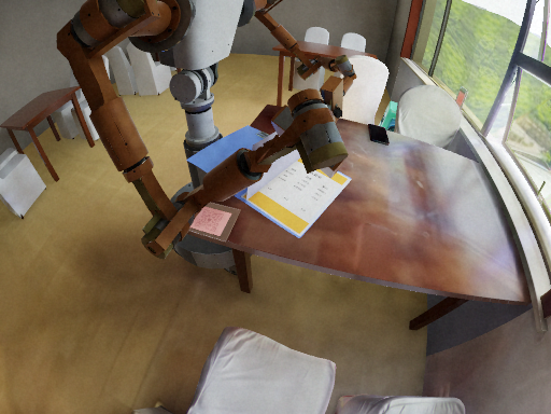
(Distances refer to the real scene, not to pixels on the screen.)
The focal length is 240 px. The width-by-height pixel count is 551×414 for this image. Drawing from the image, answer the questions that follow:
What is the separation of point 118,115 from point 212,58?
1.359ft

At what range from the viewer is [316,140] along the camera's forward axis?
26.8 cm

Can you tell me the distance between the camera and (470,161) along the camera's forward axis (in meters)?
0.94

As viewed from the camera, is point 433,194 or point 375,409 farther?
point 433,194

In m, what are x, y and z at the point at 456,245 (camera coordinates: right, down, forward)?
(0.571, 0.120, 0.597)

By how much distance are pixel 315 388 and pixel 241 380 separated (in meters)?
0.24

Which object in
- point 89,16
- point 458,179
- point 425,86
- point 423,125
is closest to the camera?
point 89,16

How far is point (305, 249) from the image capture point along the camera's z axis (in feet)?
1.91

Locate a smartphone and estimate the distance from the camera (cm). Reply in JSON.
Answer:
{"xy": [377, 133], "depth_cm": 98.0}

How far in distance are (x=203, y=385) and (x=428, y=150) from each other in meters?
1.32

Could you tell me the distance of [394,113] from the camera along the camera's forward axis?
6.134 ft

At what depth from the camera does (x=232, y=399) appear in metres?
0.57

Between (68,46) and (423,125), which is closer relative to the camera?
(68,46)

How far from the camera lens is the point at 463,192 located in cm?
76.8

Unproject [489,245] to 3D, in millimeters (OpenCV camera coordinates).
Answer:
(748, 134, 595)

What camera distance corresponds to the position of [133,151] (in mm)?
338

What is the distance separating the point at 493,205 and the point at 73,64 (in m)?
1.37

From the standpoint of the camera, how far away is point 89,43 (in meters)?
0.22
